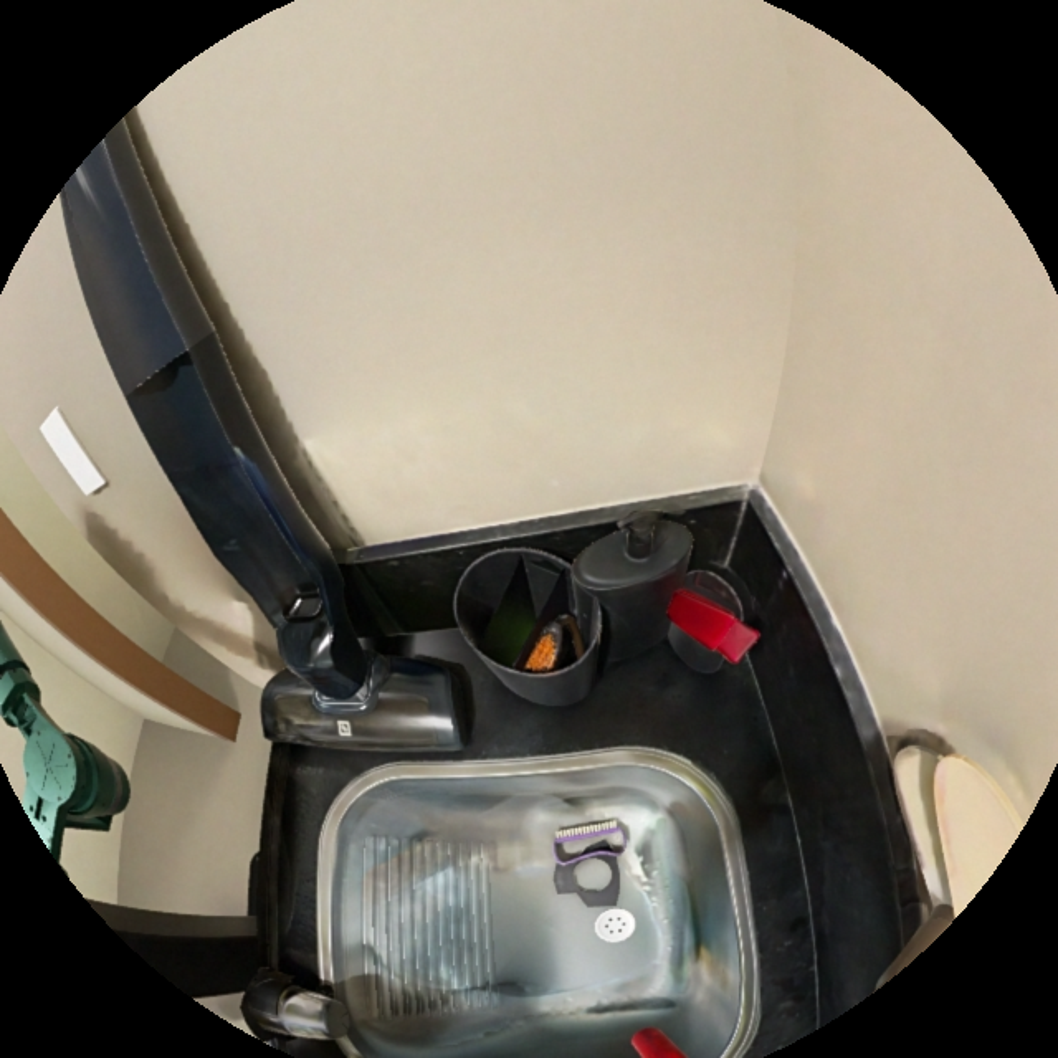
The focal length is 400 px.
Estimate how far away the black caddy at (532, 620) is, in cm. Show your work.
Real span ~ 16.8 cm
Edges: (477, 559), (593, 686)
Apparent span = sqrt((593 - 477)**2 + (686 - 559)**2) = 172 px
Depth = focal length * real span / apparent span = 400 * 16.8 / 172 = 39.1 cm
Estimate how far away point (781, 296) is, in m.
0.224
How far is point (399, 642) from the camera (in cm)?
48.2
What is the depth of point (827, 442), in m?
0.233
